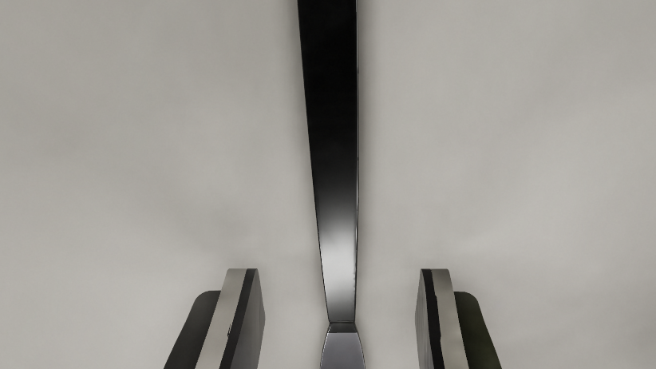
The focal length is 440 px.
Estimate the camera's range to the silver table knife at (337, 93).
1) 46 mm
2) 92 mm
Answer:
2)
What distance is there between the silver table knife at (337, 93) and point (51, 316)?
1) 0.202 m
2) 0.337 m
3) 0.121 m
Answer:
3)
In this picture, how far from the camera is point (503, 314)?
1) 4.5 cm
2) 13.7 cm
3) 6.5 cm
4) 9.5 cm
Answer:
2)
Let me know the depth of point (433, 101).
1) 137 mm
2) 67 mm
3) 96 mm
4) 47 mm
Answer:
3)
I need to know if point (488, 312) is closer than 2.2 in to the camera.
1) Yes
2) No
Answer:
2)
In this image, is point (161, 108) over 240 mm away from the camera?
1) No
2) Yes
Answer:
1)
